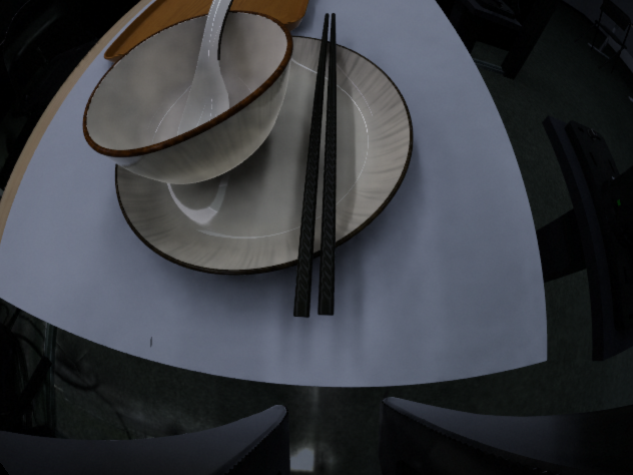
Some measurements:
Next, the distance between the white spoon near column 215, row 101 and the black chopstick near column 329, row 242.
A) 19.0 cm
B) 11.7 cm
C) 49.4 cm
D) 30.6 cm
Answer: B
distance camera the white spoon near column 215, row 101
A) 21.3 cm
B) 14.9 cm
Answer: B
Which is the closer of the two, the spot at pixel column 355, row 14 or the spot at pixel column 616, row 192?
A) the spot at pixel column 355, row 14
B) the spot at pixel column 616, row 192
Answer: B
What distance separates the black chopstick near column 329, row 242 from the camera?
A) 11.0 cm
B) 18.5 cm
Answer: A
